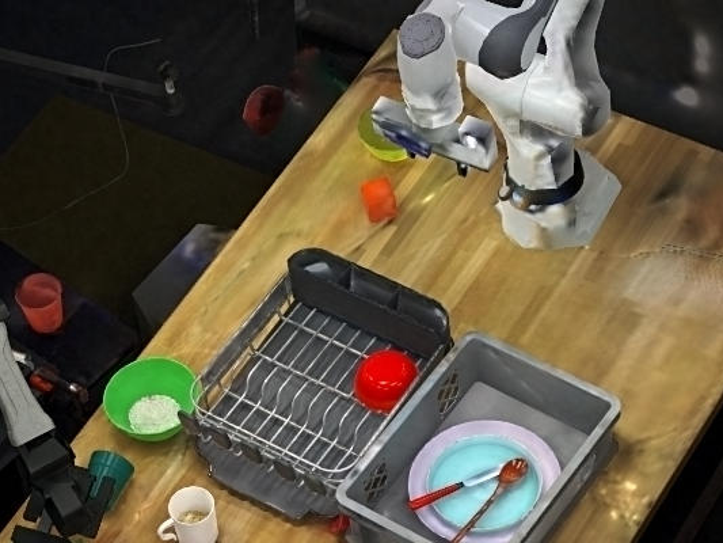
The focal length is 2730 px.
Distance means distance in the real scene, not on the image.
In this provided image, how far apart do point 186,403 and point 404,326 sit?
390 mm

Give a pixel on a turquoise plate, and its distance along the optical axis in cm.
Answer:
(495,517), 432.8 cm

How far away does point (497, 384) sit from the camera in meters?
4.482

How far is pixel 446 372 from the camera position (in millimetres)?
4399

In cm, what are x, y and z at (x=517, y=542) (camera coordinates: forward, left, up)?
(416.3, -23.8, -41.3)

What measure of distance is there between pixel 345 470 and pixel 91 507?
1.314ft

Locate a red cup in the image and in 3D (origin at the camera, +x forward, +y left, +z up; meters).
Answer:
(41,303), at (4.669, 0.548, -0.055)

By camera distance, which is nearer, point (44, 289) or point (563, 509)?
point (563, 509)

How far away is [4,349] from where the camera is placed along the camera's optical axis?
4083mm

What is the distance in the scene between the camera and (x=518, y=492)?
4356 millimetres

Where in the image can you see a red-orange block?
(383,204)

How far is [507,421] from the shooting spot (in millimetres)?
4453

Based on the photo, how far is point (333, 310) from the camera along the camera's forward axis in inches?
178.48

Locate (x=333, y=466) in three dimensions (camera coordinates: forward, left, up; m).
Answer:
(4.401, 0.046, -0.314)

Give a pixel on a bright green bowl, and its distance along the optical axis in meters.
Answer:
(164,376), 4.530 meters

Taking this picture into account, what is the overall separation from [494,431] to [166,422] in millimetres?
543

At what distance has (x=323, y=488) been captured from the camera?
4.258 m

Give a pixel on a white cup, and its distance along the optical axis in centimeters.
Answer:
(198,532), 430.3 centimeters

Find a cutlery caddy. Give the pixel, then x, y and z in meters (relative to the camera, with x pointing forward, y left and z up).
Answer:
(394,316), at (4.437, -0.053, -0.074)

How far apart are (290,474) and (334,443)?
0.131 metres

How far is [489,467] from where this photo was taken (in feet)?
14.406
